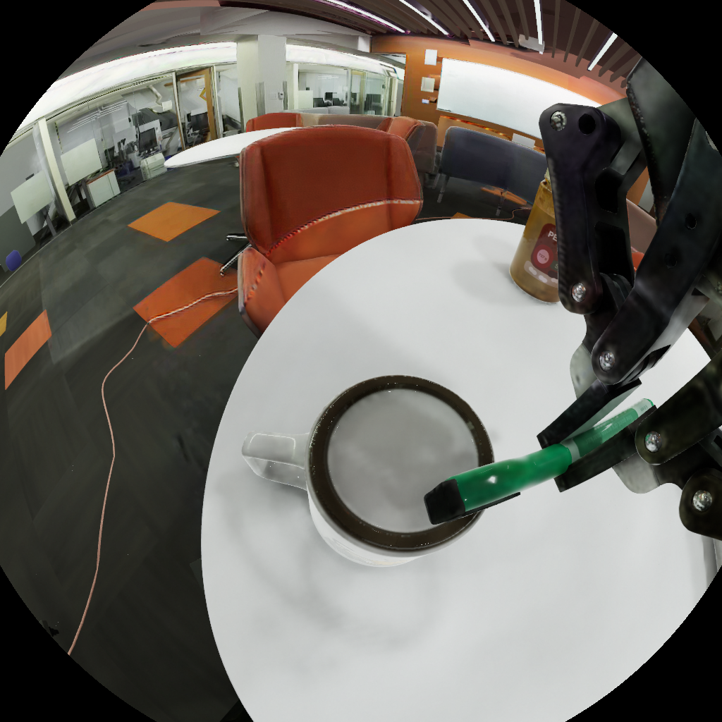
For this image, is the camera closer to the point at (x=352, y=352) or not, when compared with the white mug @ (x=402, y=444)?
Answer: no
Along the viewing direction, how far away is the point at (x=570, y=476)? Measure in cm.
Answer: 7 cm
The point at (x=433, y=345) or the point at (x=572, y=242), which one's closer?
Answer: the point at (x=572, y=242)
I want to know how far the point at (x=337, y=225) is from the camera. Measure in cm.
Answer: 84 cm
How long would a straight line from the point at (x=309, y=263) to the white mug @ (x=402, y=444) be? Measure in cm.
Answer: 80 cm
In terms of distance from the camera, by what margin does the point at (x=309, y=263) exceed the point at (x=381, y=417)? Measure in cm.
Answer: 71 cm
